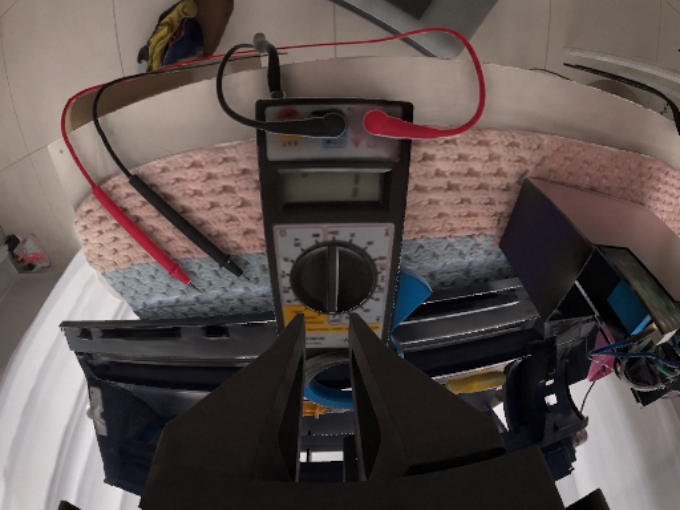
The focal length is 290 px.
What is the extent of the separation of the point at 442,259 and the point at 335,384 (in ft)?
0.492

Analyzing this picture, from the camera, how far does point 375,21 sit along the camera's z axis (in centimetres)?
56.1

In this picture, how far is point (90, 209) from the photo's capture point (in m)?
0.155

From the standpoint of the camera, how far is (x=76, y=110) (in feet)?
0.468

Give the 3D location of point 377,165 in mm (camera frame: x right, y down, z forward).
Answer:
(15, -37, 116)

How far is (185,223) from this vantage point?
0.162 metres

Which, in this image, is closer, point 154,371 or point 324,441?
point 154,371

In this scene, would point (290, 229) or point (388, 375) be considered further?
point (290, 229)

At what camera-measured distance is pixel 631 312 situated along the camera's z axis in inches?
3.52

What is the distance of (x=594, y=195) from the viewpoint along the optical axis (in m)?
0.151

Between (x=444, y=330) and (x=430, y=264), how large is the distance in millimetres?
51

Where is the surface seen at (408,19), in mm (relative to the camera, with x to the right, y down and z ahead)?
(150, -516, 487)

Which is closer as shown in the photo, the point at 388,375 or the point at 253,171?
the point at 388,375

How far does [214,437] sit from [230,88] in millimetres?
147

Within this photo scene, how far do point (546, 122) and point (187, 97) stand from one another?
8.09 inches

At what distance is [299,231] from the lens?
0.129 metres

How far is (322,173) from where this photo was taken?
0.399 ft
